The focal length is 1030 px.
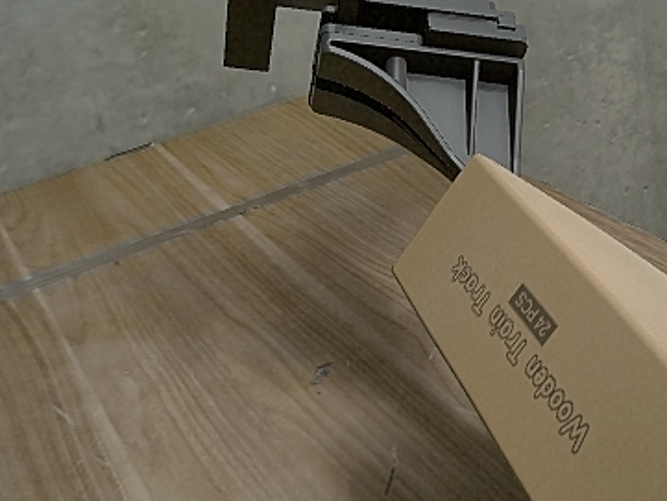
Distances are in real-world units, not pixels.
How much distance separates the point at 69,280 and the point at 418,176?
0.987 ft

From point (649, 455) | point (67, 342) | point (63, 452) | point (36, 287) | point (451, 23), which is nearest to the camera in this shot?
point (649, 455)

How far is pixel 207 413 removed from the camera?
2.061 feet

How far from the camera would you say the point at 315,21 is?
1103 mm

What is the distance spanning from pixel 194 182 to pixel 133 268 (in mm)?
161

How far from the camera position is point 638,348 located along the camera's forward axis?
1.074 feet

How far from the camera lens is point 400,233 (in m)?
0.794

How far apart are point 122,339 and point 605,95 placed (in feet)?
2.689

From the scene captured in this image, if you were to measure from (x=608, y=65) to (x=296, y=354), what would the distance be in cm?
80.0

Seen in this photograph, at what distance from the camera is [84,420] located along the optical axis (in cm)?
64.4

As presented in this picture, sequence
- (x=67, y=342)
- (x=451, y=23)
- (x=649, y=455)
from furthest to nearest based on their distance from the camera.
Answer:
(x=67, y=342), (x=451, y=23), (x=649, y=455)

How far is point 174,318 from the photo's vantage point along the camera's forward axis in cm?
73.6

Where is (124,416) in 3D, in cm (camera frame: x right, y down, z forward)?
(-12.7, 10.1, 64.0)

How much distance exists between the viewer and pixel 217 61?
1.070 m

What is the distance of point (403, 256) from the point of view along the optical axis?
0.470 meters

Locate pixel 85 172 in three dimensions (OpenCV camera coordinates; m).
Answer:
(-0.245, -0.077, 1.023)

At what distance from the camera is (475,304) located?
410 mm

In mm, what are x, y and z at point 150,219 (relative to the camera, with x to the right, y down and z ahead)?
(-158, -28, 897)

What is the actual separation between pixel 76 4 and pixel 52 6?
23 mm

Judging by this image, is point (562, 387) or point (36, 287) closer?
point (562, 387)

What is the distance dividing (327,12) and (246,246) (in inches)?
13.56

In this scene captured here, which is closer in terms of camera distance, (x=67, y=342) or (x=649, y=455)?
(x=649, y=455)

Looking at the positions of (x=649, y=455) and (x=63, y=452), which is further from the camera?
(x=63, y=452)
